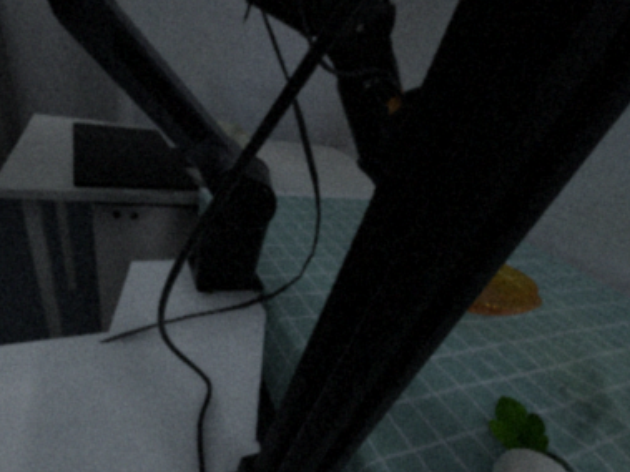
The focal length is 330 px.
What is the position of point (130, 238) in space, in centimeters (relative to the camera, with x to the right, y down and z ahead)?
(-48.1, 0.6, 77.0)

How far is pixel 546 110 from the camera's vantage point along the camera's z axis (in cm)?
8.4

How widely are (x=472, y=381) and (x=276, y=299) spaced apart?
0.835ft

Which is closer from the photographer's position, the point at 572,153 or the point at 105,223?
the point at 572,153

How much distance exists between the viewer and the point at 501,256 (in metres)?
0.108

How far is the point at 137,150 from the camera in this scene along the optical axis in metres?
0.902

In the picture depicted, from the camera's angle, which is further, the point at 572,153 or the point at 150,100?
the point at 150,100

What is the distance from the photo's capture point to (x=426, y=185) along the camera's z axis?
109mm

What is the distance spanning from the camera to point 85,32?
0.283 metres

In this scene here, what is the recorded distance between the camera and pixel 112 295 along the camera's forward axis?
81.1 centimetres

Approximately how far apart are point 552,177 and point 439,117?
0.095ft

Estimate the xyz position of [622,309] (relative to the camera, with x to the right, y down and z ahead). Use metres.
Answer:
(0.548, 0.159, 0.785)

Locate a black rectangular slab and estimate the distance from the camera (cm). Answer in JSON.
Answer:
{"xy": [123, 165], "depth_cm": 77.5}

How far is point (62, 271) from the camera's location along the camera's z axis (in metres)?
1.336

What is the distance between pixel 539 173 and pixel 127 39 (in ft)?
1.105

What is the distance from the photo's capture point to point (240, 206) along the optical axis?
36.4 centimetres

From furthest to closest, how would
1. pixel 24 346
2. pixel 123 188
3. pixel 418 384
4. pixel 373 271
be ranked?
pixel 123 188, pixel 418 384, pixel 24 346, pixel 373 271

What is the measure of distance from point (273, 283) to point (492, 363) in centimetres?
30.5
